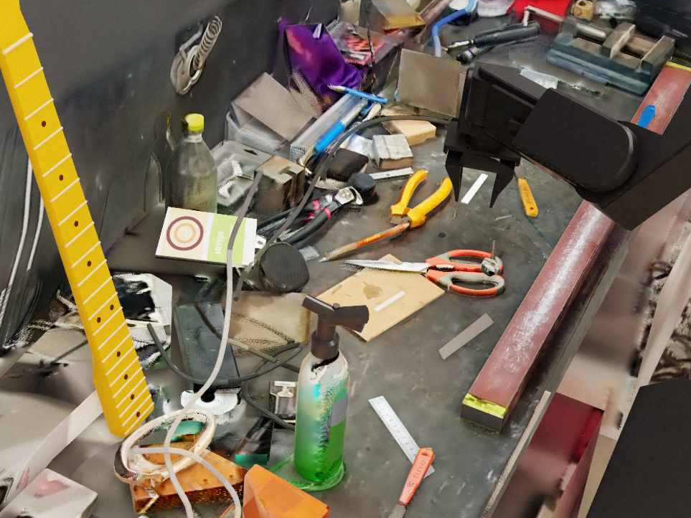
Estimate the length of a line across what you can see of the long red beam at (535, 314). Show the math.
True size ≈ 5.5 cm
Edge pixels: (519, 306), (557, 327)
Apparent size = √((557 − 519)² + (327 − 306)²) = 43 px
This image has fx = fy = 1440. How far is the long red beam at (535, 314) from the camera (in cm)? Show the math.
Depth = focal length × true size ÷ apparent size = 1440 × 5.5 ÷ 43 = 184.2 cm
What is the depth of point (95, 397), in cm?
161.2
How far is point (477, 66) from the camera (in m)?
1.832
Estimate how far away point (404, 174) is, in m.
2.081
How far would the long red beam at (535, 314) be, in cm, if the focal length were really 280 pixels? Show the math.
Depth = focal length × true size ÷ apparent size = 280 × 5.5 ÷ 43 = 35.8 cm
